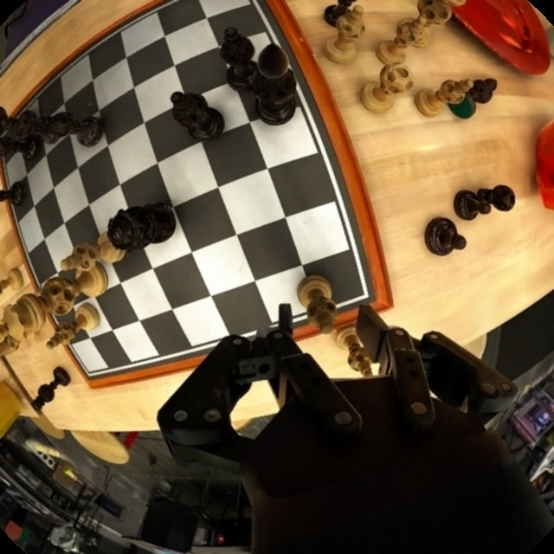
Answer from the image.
Measured at the fingertips, my distance to the spot at pixel (229, 9) is 27 centimetres.
The left-right offset of the spot at pixel (369, 225) with respect to the end effector is 4 centimetres right.
The distance from the fingertips to the spot at pixel (7, 169) is 38 centimetres.
The up/down move of the end effector in its own frame that lines it up with the spot at pixel (369, 225) is 5 centimetres up.
Counting only the direction the gripper points, the spot at pixel (369, 225) is ahead of the jaw tips by 5 centimetres.
